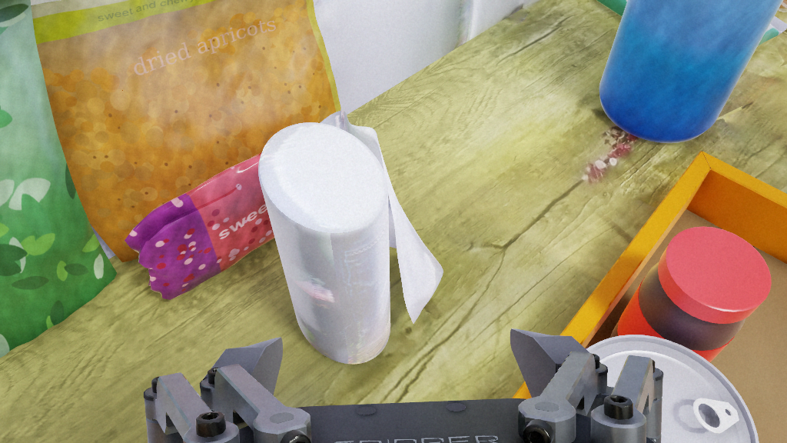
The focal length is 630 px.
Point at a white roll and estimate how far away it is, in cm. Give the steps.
Position in the image: (334, 306)
Opposite edges: (282, 266), (401, 207)
Size in pixels = √((401 - 282)² + (266 - 207)²) = 133 px
Physical size ≈ 8.1 cm
Depth = focal length · physical size / size in pixels = 630 · 8.1 / 133 = 38.4 cm
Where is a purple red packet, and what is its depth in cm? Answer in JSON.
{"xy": [212, 224], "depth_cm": 41.9}
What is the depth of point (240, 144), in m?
0.447
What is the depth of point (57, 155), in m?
0.365
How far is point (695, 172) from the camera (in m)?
0.463
